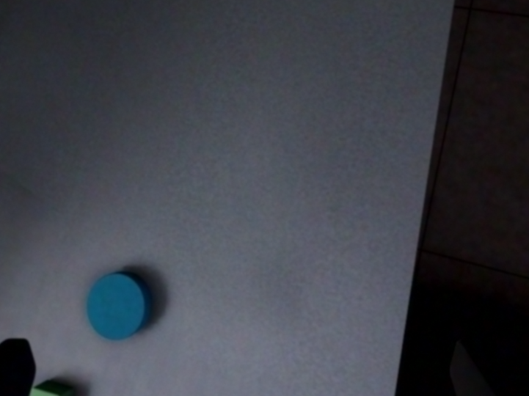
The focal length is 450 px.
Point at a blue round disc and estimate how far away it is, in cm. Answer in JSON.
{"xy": [115, 304], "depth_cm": 36.9}
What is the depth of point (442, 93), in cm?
107.7
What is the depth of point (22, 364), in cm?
8.7
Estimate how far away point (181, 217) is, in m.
0.385
